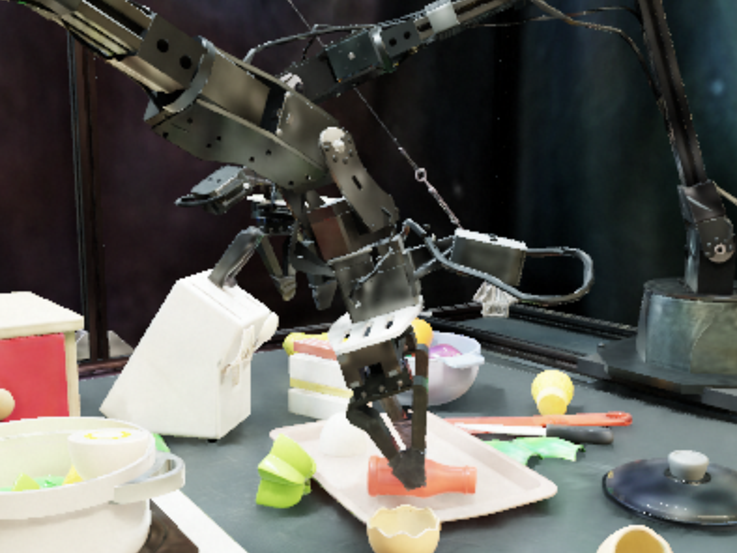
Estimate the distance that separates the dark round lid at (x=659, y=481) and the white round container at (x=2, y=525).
42.7 cm.
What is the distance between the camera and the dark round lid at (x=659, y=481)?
62.0 cm.
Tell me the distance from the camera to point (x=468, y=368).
84.5 cm.
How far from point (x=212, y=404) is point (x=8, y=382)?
15.5 cm.
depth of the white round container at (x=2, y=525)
41.3 cm.
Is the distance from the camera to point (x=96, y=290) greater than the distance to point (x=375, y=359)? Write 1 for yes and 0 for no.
1
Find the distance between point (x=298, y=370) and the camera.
82.7 cm.
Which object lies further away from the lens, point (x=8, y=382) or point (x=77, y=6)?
Point (x=8, y=382).
